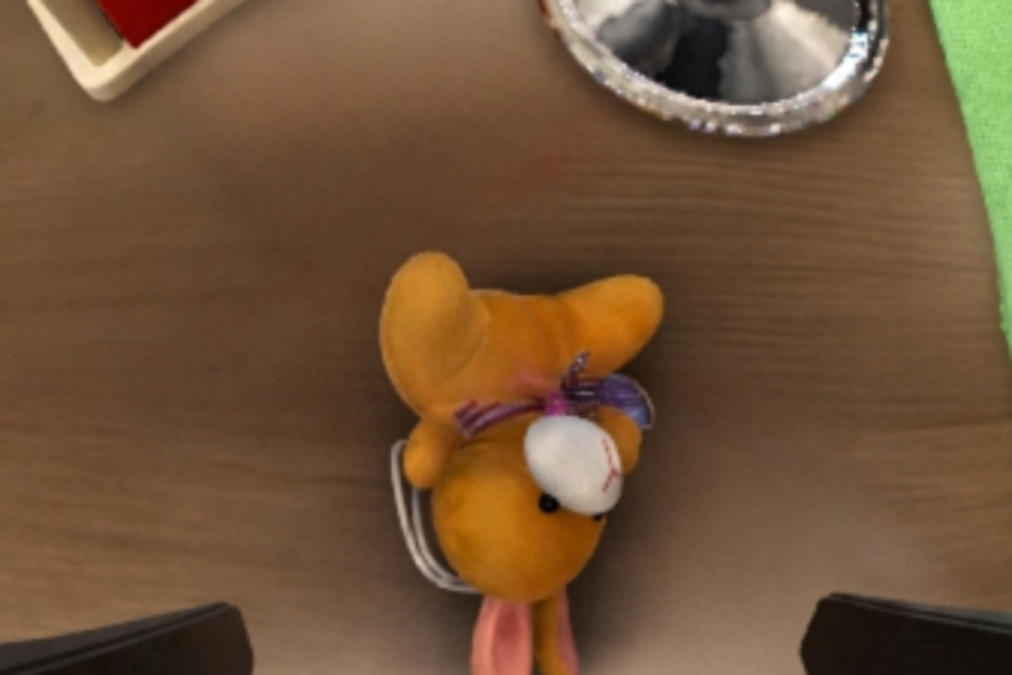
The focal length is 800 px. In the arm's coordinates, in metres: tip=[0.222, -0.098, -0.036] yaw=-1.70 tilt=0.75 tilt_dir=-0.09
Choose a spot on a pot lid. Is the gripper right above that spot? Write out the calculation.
Pot lid: at (703, 13)
Going straight down, the gripper lands at: (526, 601)
Offset right in the image ≈ 0.046 m
Offset up in the image ≈ 0.135 m
Image right, in the arm's axes = (cos(yaw), sin(yaw)) = (cos(-1.70), sin(-1.70)) = (-0.129, -0.992)
Image up, in the arm's axes = (-sin(yaw), cos(yaw)) = (0.992, -0.129)
Move = offset right × image right + offset up × image up = 0.046 × (-0.129, -0.992) + 0.135 × (0.992, -0.129) = (0.128, -0.063) m
Goal = tip + move = (0.222, -0.098) + (0.128, -0.063) = (0.350, -0.161) m
Distance to move = √(0.128² + (-0.063)²) = 0.143 m
Lined up (within 0.02 m)? 0.143 ≥ 0.02, so no
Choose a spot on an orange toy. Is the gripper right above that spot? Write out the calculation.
Orange toy: at (519, 426)
Going straight down, the gripper lands at: (526, 601)
Offset right in the image ≈ -0.001 m
Offset up in the image ≈ 0.032 m
Image right, in the arm's axes = (cos(yaw), sin(yaw)) = (cos(-1.70), sin(-1.70)) = (-0.129, -0.992)
Image up, in the arm's axes = (-sin(yaw), cos(yaw)) = (0.992, -0.129)
Move = offset right × image right + offset up × image up = -0.001 × (-0.129, -0.992) + 0.032 × (0.992, -0.129) = (0.032, -0.003) m
Goal = tip + move = (0.222, -0.098) + (0.032, -0.003) = (0.254, -0.101) m
Distance to move = √(0.032² + (-0.003)²) = 0.032 m
Lined up (within 0.02 m)? 0.032 ≥ 0.02, so no
